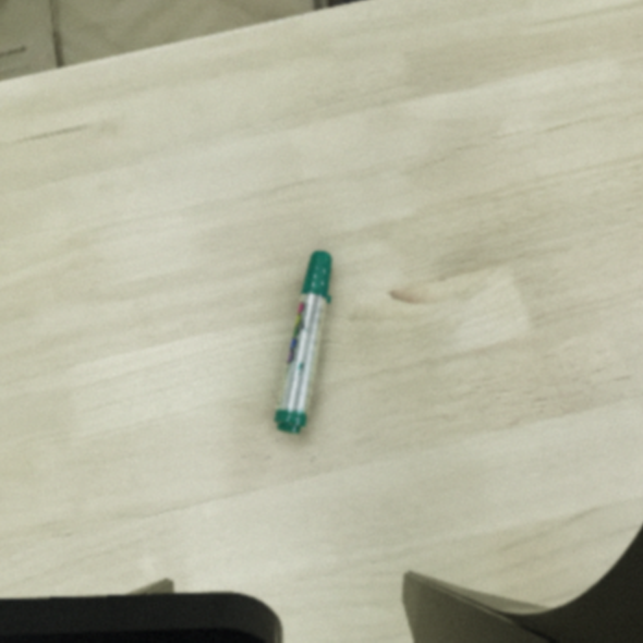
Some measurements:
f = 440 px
1. Compute the distance along the gripper's forward axis from the finger tips to the marker at pixel (302, 348). A rough figure will do. Tell me briefly.
The marker at pixel (302, 348) is 5 inches ahead.
2. To aim at the marker at pixel (302, 348), where should the TCP go, across and up or down? A rough figure will do. Tell me briefly.
It needs 0 inches right and 1 inch up.
3. to reach the spot at pixel (230, 36) the gripper should move how much each direction in its frame
A rough figure will do. Tell me briefly.
I'd say 2 inches left, 9 inches up and 13 inches forward.
4. From the tips of the fingers, how far forward along the approach axis is the spot at pixel (326, 534)? A rough figure will do. Tell me briefly.
4 inches or so.
